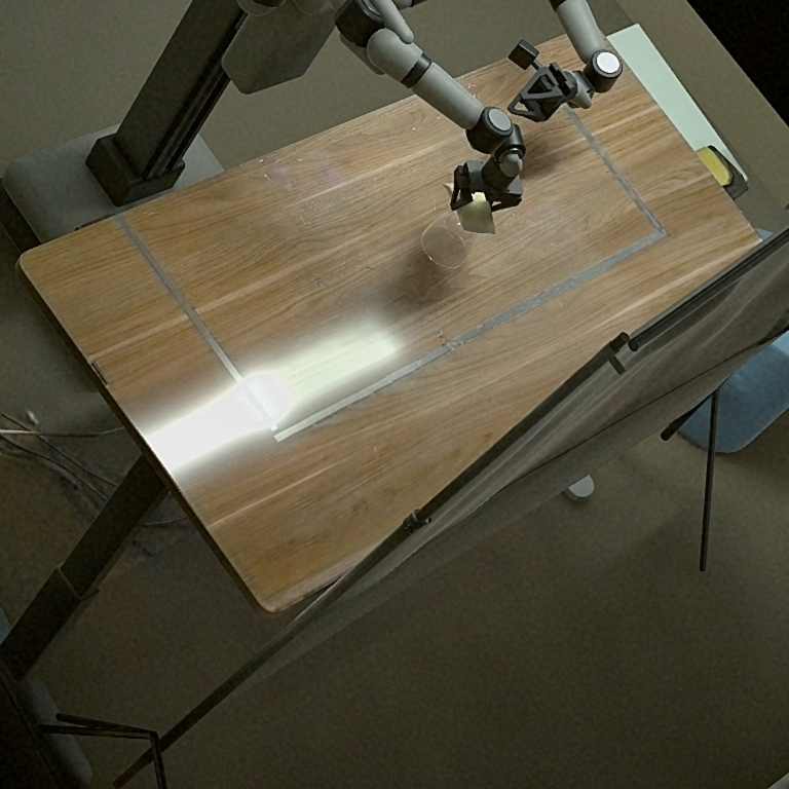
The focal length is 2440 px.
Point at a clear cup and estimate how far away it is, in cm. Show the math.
Pixel: (442, 241)
Edges: (431, 223), (467, 258)
Apparent size = √((467 − 431)² + (258 − 223)²) = 50 px
Real size ≈ 9.2 cm
Depth = focal length × real size / apparent size = 2440 × 9.2 / 50 = 449.0 cm
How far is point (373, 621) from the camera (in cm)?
503.3
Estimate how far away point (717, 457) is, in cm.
569.0
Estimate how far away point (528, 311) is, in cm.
445.0
